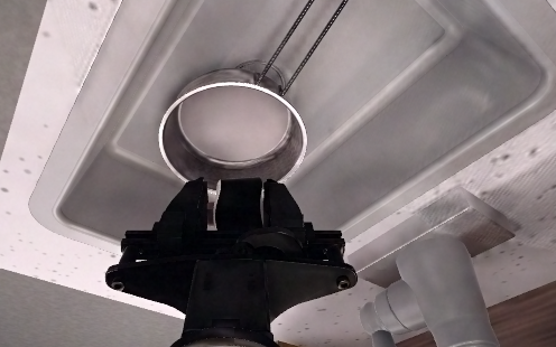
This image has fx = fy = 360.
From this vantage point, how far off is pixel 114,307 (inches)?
Looks like 64.0 in.
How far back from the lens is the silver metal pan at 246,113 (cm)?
Maybe 25.3 cm.
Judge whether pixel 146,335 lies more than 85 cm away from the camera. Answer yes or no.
yes
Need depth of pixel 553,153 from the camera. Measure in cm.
Its depth is about 20.6 cm.
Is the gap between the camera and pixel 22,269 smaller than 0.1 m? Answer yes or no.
no
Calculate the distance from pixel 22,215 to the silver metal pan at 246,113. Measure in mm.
Roughly 159 mm.
